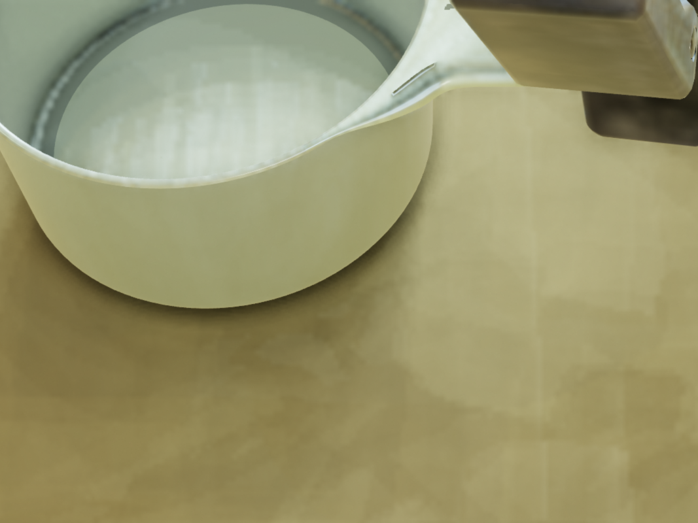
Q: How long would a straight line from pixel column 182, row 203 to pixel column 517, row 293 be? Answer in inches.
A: 2.8
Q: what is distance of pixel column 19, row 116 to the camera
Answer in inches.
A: 21.9
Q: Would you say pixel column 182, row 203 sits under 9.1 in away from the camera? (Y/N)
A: N
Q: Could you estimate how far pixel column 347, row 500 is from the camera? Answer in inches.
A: 20.4
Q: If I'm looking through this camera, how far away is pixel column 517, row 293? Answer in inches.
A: 21.2
